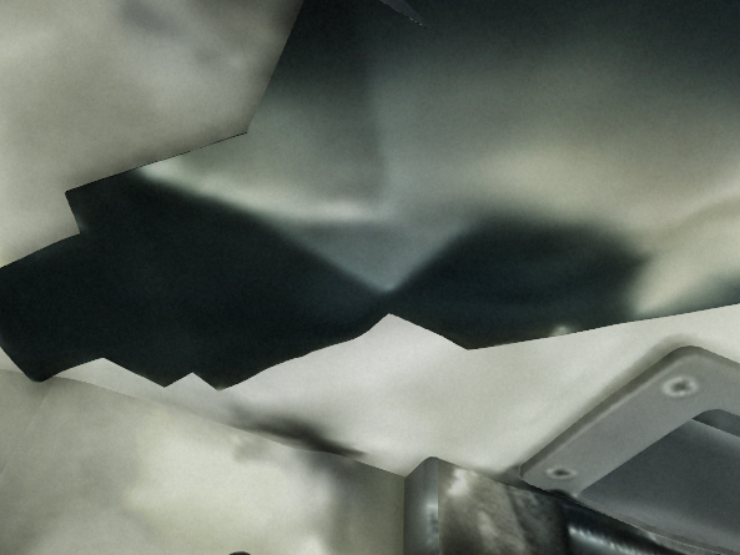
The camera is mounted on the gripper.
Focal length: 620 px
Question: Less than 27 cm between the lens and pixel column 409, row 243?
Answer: Yes.

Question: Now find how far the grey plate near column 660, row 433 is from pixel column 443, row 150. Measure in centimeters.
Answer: 9.7 cm.

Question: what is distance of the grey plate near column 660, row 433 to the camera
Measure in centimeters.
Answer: 15.4 cm.

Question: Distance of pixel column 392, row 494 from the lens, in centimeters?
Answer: 17.9 cm.

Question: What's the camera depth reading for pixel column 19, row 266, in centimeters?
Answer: 13.6 cm.

